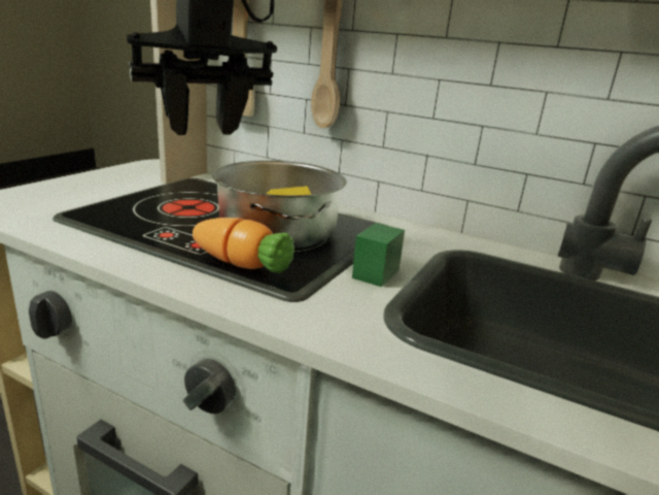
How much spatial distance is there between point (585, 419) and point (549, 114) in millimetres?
283

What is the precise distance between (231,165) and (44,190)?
22.6cm

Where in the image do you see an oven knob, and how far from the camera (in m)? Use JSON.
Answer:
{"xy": [202, 381], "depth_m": 0.357}

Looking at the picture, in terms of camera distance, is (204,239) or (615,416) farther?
(204,239)

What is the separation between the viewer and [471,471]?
0.937 feet

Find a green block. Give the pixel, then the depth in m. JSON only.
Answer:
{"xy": [381, 245], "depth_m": 0.378}

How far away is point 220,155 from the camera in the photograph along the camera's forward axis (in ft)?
2.089

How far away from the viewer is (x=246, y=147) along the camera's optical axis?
61.5cm

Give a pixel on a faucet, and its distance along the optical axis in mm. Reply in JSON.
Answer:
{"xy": [607, 178], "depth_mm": 404}

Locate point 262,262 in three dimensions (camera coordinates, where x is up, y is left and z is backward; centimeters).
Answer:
(-1.1, 5.0, -37.4)

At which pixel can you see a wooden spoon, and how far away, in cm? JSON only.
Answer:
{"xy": [327, 114], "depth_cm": 52.5}

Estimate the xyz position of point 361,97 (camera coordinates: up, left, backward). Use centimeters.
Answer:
(15.7, -3.4, -52.5)

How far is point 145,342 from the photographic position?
0.397m

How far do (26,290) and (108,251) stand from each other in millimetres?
113

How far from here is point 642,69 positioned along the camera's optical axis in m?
0.404

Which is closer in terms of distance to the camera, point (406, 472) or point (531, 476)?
point (531, 476)

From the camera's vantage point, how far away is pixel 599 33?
16.13 inches

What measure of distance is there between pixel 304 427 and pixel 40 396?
1.102 feet

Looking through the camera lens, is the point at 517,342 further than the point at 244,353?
Yes

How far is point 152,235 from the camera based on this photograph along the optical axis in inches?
17.29

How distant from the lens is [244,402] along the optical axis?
36.3 centimetres
